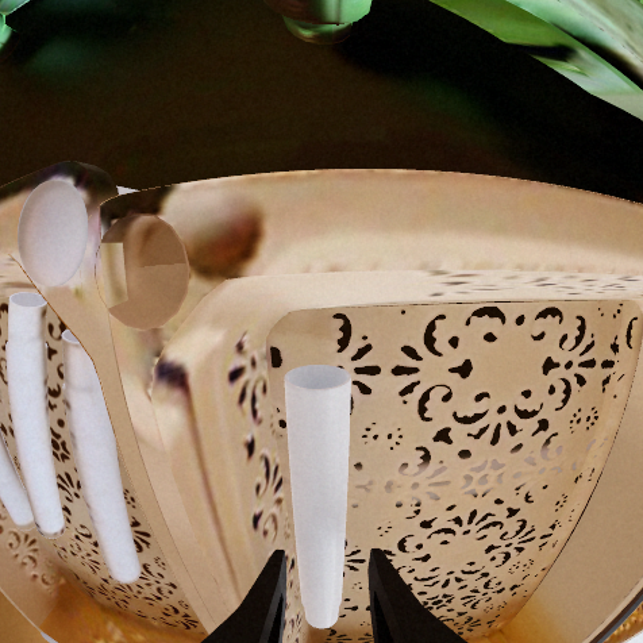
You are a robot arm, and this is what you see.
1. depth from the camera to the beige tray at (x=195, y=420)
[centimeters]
Approx. 6.7 cm
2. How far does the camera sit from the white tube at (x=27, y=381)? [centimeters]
Approx. 9.5 cm
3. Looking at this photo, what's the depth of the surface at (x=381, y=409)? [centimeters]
Approx. 10.7 cm
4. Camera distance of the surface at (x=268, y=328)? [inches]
Approx. 3.9 in
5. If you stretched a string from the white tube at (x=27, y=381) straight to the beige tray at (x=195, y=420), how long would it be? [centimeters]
Approx. 9.1 cm
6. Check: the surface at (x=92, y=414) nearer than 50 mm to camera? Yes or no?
No
